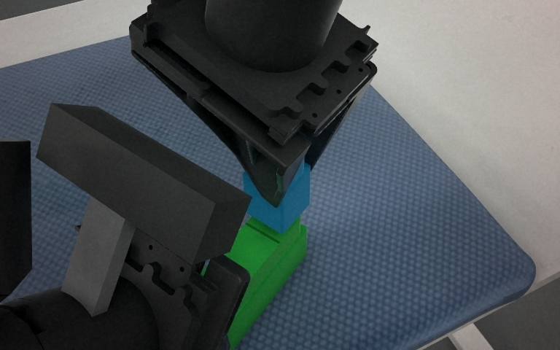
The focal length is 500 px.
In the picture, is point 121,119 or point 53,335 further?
point 121,119

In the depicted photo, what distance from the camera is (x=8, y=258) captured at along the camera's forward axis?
0.524 ft

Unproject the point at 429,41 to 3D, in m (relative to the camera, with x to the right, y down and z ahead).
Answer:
(0.184, -0.163, 0.617)

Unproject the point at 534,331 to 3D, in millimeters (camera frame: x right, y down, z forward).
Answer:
(582, 358, 1151)

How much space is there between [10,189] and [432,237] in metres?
0.33

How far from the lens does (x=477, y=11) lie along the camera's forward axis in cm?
65.9

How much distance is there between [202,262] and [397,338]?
0.18m

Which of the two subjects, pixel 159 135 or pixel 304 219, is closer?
pixel 304 219

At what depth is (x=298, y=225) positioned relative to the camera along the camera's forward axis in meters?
0.35

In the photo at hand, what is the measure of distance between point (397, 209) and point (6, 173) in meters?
0.33

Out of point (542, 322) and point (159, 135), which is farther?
point (542, 322)

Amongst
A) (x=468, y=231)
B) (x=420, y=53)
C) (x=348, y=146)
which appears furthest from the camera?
(x=420, y=53)

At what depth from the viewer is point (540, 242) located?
42.9 cm

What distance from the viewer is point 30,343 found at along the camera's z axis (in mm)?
179

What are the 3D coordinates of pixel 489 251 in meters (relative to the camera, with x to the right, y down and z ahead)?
(0.166, 0.060, 0.398)

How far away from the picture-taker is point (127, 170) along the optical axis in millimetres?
191

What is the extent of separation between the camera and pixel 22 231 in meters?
0.17

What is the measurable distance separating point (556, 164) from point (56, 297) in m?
0.46

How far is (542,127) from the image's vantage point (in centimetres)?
51.9

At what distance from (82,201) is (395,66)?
372mm

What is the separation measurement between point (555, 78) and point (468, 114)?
0.415 ft

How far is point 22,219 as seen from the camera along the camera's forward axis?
169 mm

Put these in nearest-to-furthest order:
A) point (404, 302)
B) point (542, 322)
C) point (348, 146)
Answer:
1. point (404, 302)
2. point (348, 146)
3. point (542, 322)
